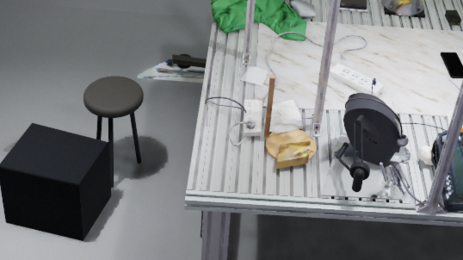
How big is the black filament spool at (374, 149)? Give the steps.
Actual size ≈ 31.1 cm
Endpoints: (362, 197), (387, 105)
Apparent size = √((387 − 362)² + (197 − 105)²) = 95 px
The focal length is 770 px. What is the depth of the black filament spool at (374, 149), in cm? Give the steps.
Distance = focal length × actual size ÷ apparent size = 770 × 31.1 ÷ 95 = 252.1 cm
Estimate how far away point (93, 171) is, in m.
3.08
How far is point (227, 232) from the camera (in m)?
2.61
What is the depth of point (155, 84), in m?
4.05
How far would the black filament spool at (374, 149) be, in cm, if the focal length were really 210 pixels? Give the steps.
Distance = focal length × actual size ÷ apparent size = 210 × 31.1 ÷ 95 = 68.7 cm
